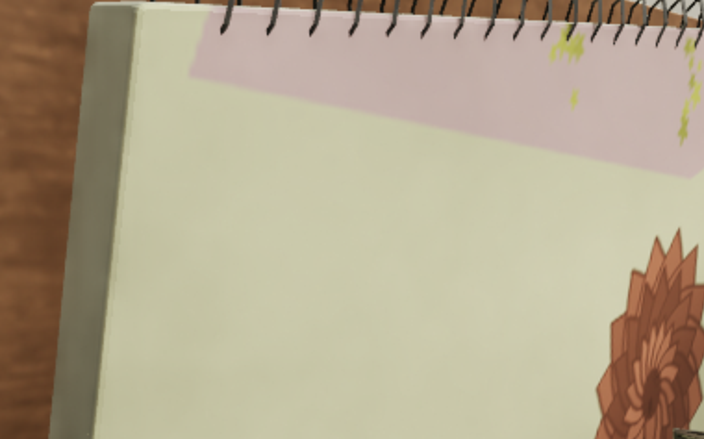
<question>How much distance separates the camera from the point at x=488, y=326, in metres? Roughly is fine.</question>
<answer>Approx. 0.17 m.</answer>
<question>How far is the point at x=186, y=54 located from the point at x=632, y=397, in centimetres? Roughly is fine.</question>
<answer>Approx. 14 cm.</answer>
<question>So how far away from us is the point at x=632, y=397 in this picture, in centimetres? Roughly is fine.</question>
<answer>Approx. 21 cm.</answer>
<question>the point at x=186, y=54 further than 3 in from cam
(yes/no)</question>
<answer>Yes.</answer>
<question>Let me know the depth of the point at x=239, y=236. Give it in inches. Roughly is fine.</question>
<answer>Approx. 5 in.</answer>
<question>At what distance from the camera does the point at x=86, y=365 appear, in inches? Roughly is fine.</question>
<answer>Approx. 5 in.</answer>
